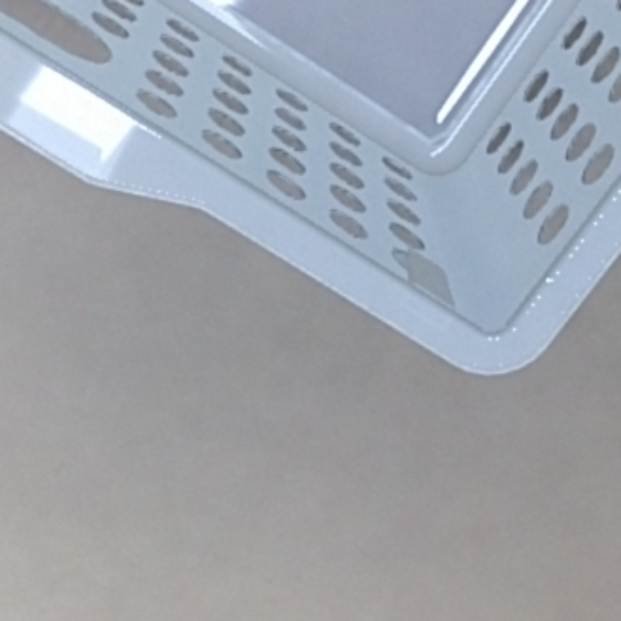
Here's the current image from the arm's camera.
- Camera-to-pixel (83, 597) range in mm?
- 346 mm.
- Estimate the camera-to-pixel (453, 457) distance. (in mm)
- 335 mm.
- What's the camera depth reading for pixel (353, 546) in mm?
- 343 mm.
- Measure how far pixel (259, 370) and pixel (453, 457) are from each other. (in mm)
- 46 mm.
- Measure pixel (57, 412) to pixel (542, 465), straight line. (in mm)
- 104 mm.
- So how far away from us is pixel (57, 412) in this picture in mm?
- 330 mm.
